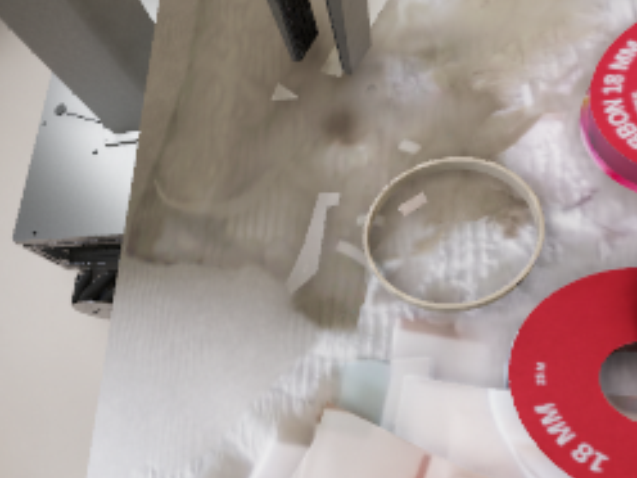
Q1. Could you check if the surface at [268, 32] is closer to the camera than 70 centimetres?
A1. Yep.

Q2. how far between the surface at [481, 32] and the thin beige ring at [535, 204]
(Unit: centimetres)
A2. 11.2

Q3. Which would the camera see as farther away: the surface at [481, 32] or the surface at [62, 55]?
A3. surface at [62, 55]

Q4. distance from camera to the thin beige ring at [535, 204]? (Unit: centimetres)
A4. 25.8

Q5. I want to know how far the surface at [91, 286] is from the camera. (Unit: centimetres)
A5. 96.9

Q6. So how far away from us is the surface at [62, 199] in this picture? (Unit: centimetres)
A6. 91.4

Q7. which one closer to camera, the surface at [556, 32] or the surface at [553, 340]?
A7. surface at [553, 340]

